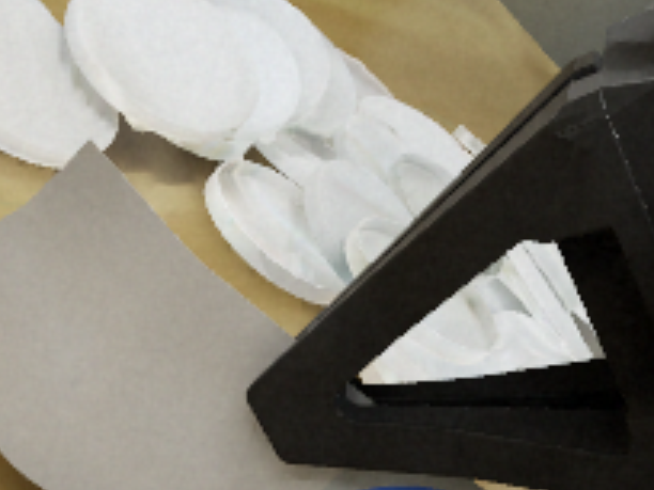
Distance of the surface at (78,52) from the lens, in cm? Digits only.
=> 33
does the white lid at (158,24) sit further than 50 cm away from the lens
=> nope
i need the depth for the surface at (203,421)
In cm, please. Digits only.
=> 20
what is distance of the surface at (504,293) to the camera
In cm, please. Digits only.
=> 43
how far is it the surface at (129,110) to the surface at (504,293)
In cm, please. Digits only.
=> 16
which is deeper the surface at (40,72) or the surface at (341,366)
=> surface at (40,72)
Estimate the camera's range to the surface at (129,110). In cm, please. Digits only.
=> 32
